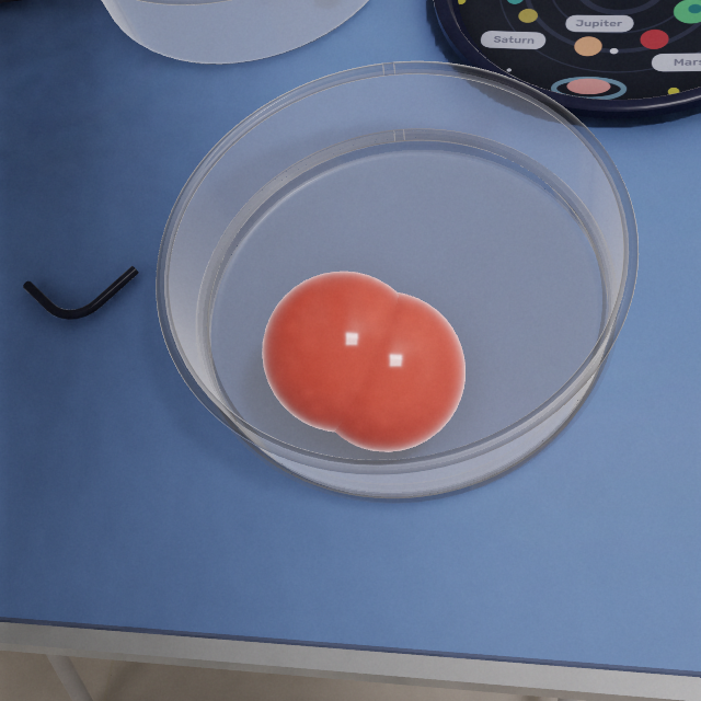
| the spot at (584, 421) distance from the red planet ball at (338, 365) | 7 cm. |
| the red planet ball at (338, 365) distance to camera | 22 cm. |
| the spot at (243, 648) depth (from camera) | 23 cm. |
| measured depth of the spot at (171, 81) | 33 cm. |
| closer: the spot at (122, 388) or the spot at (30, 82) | The spot at (122, 388). |
